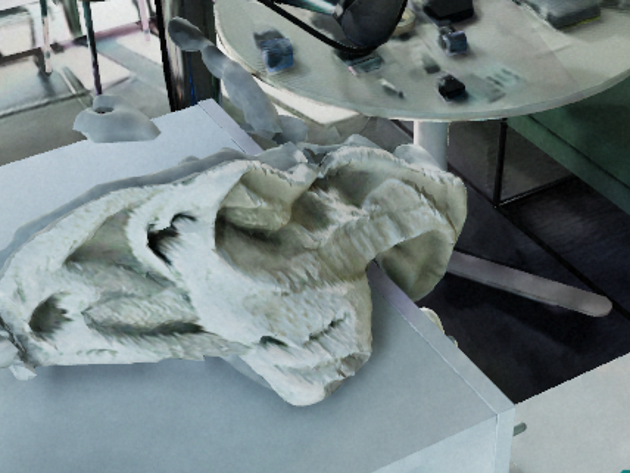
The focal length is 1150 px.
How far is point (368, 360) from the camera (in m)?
0.471
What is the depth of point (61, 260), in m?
0.454
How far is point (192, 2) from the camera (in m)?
2.190
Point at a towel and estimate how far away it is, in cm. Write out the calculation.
Pixel: (167, 257)
Edge pixels: (103, 182), (351, 375)
Apparent span = sqrt((351 - 103)^2 + (375 - 182)^2) = 314 px
Real span ≈ 12.5 cm
Depth = focal length * real span / apparent span = 1150 * 12.5 / 314 = 45.8 cm
